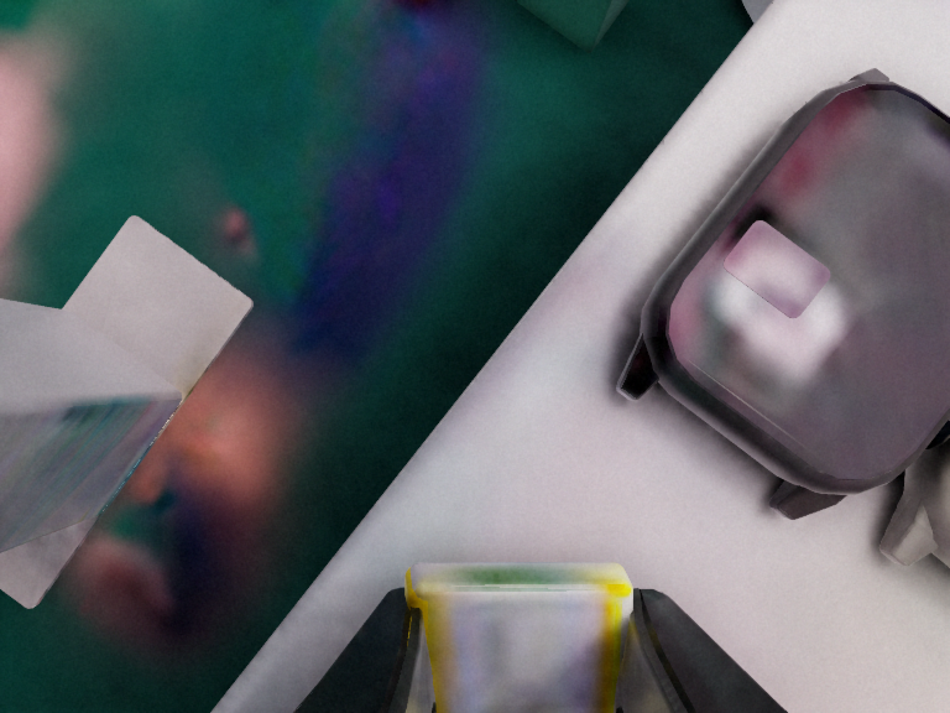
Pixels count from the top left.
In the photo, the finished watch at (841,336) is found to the right of the gripper.
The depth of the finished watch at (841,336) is 11.4 cm.
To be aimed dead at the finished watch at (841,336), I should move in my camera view up.
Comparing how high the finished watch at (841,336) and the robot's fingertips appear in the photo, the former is higher.
